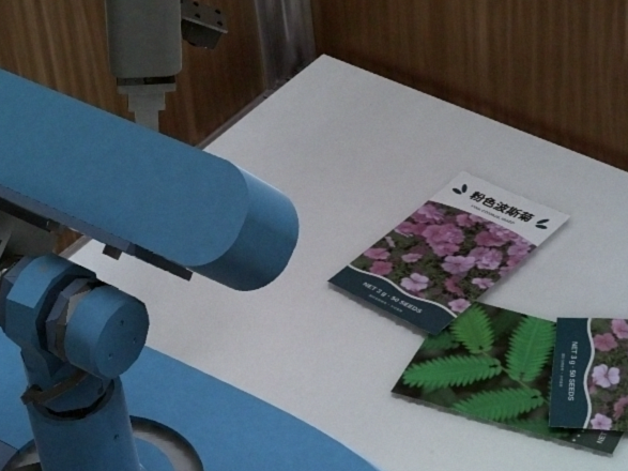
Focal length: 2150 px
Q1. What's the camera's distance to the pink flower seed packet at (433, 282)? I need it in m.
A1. The z-distance from the camera to the pink flower seed packet at (433, 282) is 1.68 meters.

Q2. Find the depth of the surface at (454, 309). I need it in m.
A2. The distance from the camera to the surface at (454, 309) is 1.65 meters.

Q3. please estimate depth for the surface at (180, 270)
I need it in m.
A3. The image puts the surface at (180, 270) at a depth of 0.84 meters.

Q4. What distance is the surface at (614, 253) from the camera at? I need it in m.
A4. From where the picture was taken, the surface at (614, 253) is about 1.69 meters away.

